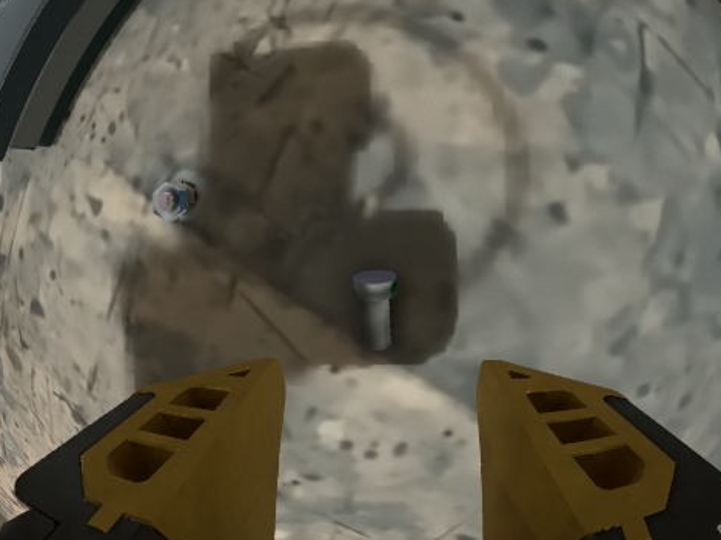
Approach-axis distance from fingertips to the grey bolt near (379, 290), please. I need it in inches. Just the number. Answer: 2.0
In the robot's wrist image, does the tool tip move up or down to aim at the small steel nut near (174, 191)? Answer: up
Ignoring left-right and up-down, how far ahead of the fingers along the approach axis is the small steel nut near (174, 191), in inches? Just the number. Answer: 2.9
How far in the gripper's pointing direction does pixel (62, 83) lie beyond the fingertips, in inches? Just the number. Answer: 3.1
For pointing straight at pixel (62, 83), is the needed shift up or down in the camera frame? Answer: up
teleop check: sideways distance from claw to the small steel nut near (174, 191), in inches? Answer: 3.7 to the left
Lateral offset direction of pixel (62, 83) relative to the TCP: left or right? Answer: left
